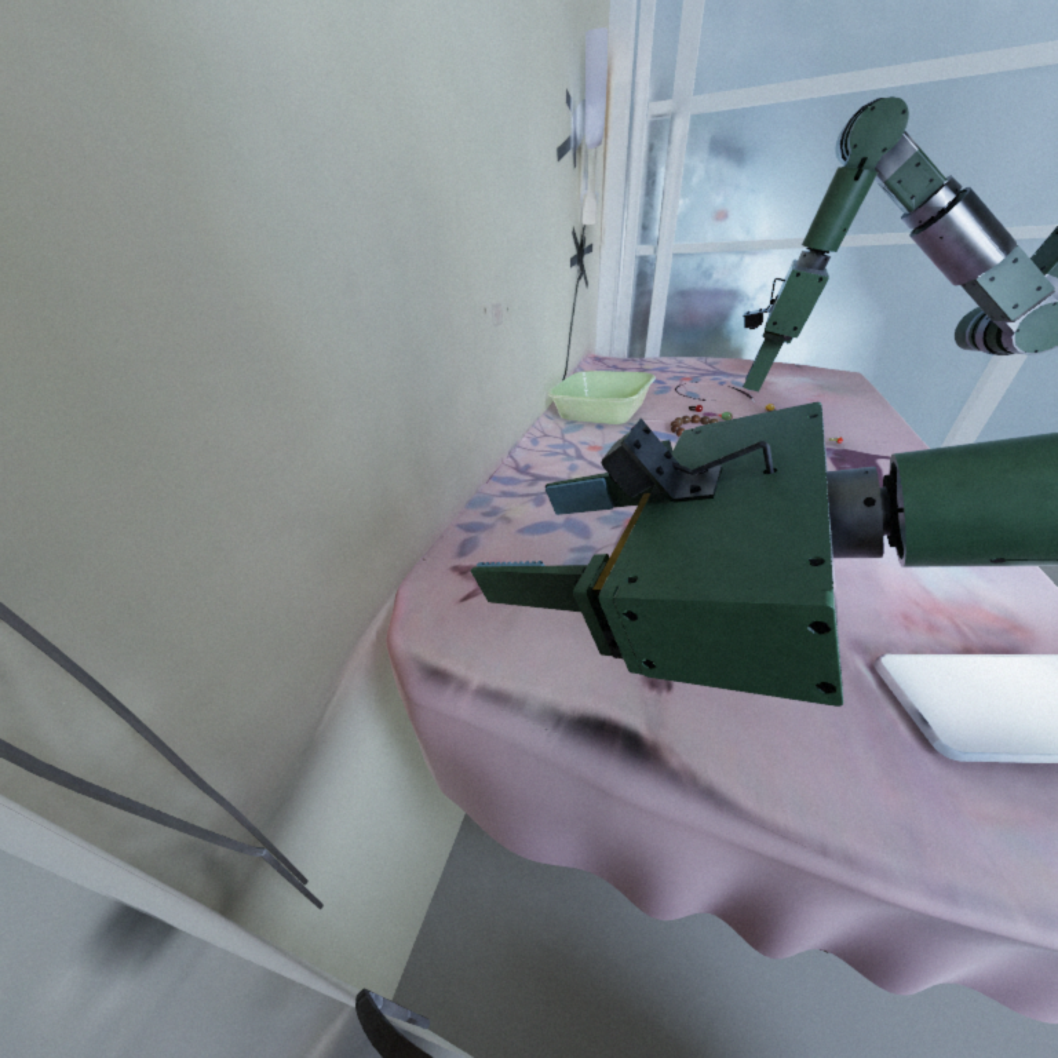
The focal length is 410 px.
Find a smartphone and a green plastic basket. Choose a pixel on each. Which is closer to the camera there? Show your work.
Smartphone: at (985, 712), depth ≈ 28.4 cm
Green plastic basket: at (575, 394), depth ≈ 87.6 cm
Compare the depths: 28.4 < 87.6
Closer: smartphone
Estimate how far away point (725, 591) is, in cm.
12.8
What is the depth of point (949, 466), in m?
0.137
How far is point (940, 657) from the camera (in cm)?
32.0
